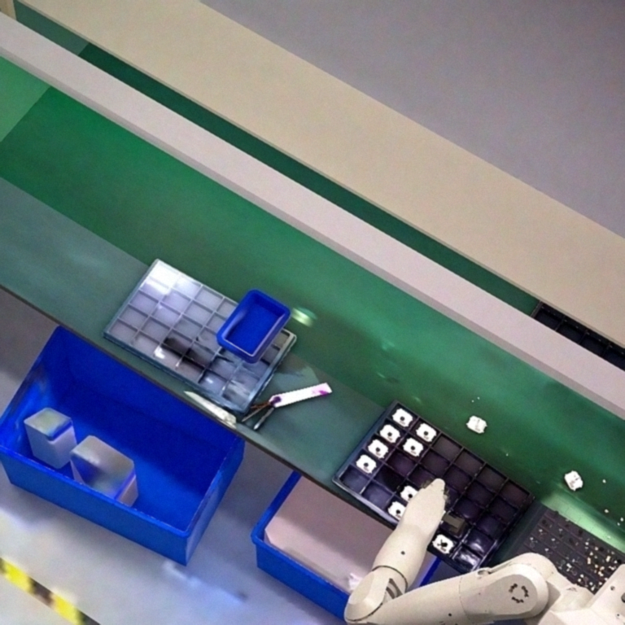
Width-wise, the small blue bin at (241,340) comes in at 0.14 m.
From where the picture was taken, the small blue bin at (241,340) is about 4.41 m away.
